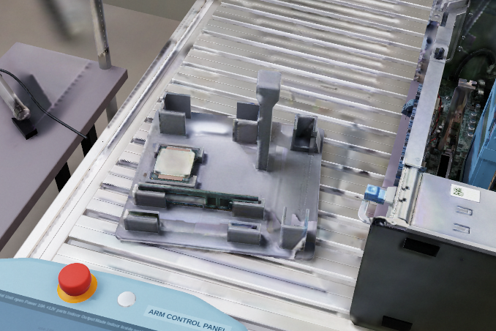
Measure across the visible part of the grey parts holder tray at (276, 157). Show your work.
Actual size ≈ 22.0 cm
Edge pixels: (142, 149), (321, 169)
Size in pixels = √((321 − 142)² + (169 − 149)²) = 180 px
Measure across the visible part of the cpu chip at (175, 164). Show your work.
Actual size ≈ 4.4 cm
Edge pixels: (155, 162), (193, 167)
Size in pixels = √((193 − 155)² + (167 − 162)²) = 38 px
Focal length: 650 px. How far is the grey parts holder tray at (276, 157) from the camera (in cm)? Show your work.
Depth = focal length × actual size / size in pixels = 650 × 22.0 / 180 = 79.4 cm
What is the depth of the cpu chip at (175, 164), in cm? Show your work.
Depth = focal length × actual size / size in pixels = 650 × 4.4 / 38 = 75.3 cm
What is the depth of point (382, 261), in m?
0.58
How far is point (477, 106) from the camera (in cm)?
88.0
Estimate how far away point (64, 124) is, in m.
1.22
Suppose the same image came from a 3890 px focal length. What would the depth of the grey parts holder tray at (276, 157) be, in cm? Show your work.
Depth = focal length × actual size / size in pixels = 3890 × 22.0 / 180 = 475.4 cm
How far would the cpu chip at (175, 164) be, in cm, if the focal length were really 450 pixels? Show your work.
Depth = focal length × actual size / size in pixels = 450 × 4.4 / 38 = 52.1 cm
